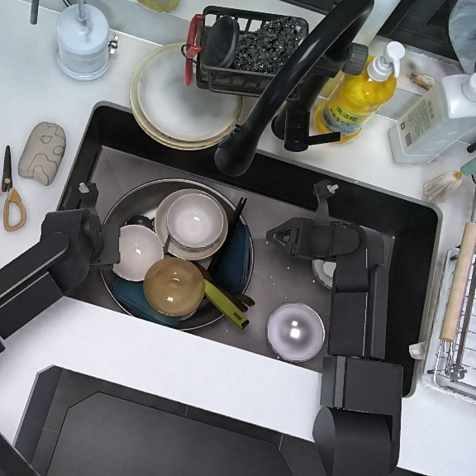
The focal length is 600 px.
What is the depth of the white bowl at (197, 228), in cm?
121.1
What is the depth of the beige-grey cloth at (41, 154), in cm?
109.7
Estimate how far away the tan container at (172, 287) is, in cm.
115.2
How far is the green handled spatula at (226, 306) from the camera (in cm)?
117.9
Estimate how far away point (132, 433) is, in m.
1.53
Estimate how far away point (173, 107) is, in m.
1.10
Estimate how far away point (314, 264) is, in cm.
121.9
